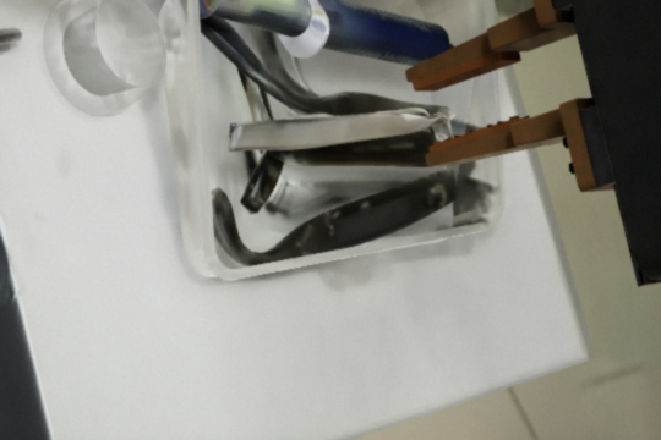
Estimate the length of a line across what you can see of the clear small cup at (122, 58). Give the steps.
Real size: about 3.7 cm
Opposite edges: (44, 58), (166, 58)
Size in the image = 166 - 44 = 122 px
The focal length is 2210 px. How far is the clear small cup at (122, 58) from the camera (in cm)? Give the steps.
Depth = focal length * real size / size in the image = 2210 * 3.7 / 122 = 67.0 cm
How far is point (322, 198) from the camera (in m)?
0.726
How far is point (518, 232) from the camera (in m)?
0.813
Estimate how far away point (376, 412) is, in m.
0.721
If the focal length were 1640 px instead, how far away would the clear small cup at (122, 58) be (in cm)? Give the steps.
Depth = focal length * real size / size in the image = 1640 * 3.7 / 122 = 49.7 cm
